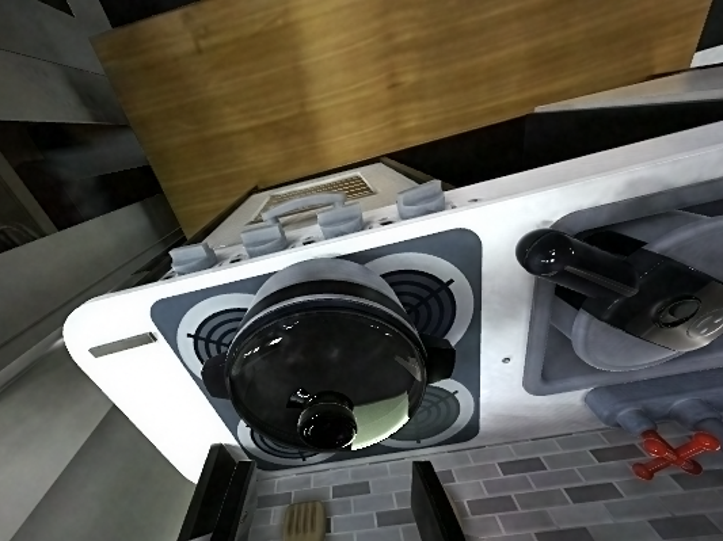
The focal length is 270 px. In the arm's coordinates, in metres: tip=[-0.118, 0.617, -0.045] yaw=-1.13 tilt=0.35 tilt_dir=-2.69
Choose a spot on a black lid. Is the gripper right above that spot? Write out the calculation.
Black lid: pixel (330, 368)
Spot straight below the gripper: (331, 419)
Offset right in the picture ≈ 0.000 m
Offset up in the picture ≈ 0.019 m
Picture right, in the arm's axes = (cos(yaw), sin(yaw)) = (cos(-1.13), sin(-1.13)) = (0.427, -0.904)
Picture up, in the arm's axes = (-sin(yaw), cos(yaw)) = (0.904, 0.427)
Move = offset right × picture right + offset up × picture up = 0.000 × (0.427, -0.904) + 0.019 × (0.904, 0.427) = (0.017, 0.008) m
Goal = tip + move = (-0.118, 0.617) + (0.017, 0.008) = (-0.101, 0.625) m
Distance to move = √(0.017² + 0.008²) = 0.019 m
Lined up (within 0.02 m)? 0.019 < 0.02, so yes
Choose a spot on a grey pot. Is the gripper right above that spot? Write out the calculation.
Grey pot: pixel (266, 300)
Spot straight below the gripper: (331, 419)
Offset right in the picture ≈ -0.035 m
Offset up in the picture ≈ 0.040 m
Picture right, in the arm's axes = (cos(yaw), sin(yaw)) = (cos(-1.13), sin(-1.13)) = (0.427, -0.904)
Picture up, in the arm's axes = (-sin(yaw), cos(yaw)) = (0.904, 0.427)
Move = offset right × picture right + offset up × picture up = -0.035 × (0.427, -0.904) + 0.040 × (0.904, 0.427) = (0.021, 0.049) m
Goal = tip + move = (-0.118, 0.617) + (0.021, 0.049) = (-0.097, 0.666) m
Distance to move = √(0.021² + 0.049²) = 0.053 m
Lined up (within 0.02 m)? 0.053 ≥ 0.02, so no
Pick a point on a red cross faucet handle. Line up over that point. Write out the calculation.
Red cross faucet handle: pixel (685, 452)
Spot straight below the gripper: (331, 419)
Offset right in the picture ≈ 0.276 m
Offset up in the picture ≈ -0.095 m
Picture right, in the arm's axes = (cos(yaw), sin(yaw)) = (cos(-1.13), sin(-1.13)) = (0.427, -0.904)
Picture up, in the arm's axes = (-sin(yaw), cos(yaw)) = (0.904, 0.427)
Move = offset right × picture right + offset up × picture up = 0.276 × (0.427, -0.904) + (-0.095) × (0.904, 0.427) = (0.032, -0.290) m
Goal = tip + move = (-0.118, 0.617) + (0.032, -0.290) = (-0.086, 0.327) m
Distance to move = √(0.032² + (-0.290)²) = 0.292 m
Lined up before the move (within 0.02 m)? 0.292 ≥ 0.02, so no
